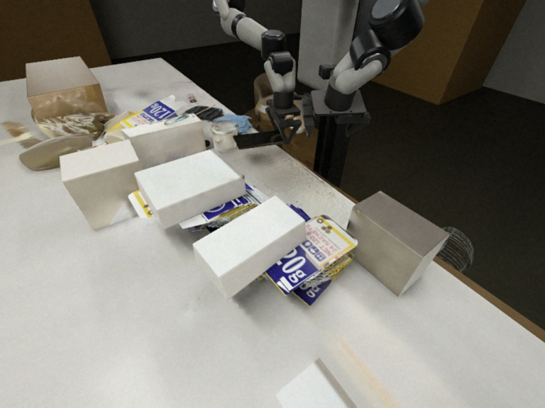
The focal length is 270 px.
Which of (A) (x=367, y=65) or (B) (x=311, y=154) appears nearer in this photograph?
(A) (x=367, y=65)

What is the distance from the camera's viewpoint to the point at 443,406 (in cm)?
40.1

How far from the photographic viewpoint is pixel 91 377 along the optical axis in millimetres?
424

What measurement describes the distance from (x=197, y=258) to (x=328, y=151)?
2.917ft

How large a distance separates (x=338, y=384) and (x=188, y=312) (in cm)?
28.0

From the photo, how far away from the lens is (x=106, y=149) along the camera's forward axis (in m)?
0.630

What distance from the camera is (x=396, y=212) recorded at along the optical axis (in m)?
0.514

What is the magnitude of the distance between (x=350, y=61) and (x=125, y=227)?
23.86 inches

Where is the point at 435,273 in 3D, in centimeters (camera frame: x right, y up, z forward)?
(34.1, -14.6, 56.9)

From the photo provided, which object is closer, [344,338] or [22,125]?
[344,338]

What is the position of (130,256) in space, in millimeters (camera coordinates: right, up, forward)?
(-309, -114, 593)

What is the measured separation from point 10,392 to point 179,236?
355mm

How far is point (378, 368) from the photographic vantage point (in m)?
0.437

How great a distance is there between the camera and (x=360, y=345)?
46.3 cm

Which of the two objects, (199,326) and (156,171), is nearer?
(199,326)

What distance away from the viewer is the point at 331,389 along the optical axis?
415 millimetres

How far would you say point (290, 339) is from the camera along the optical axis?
468 millimetres
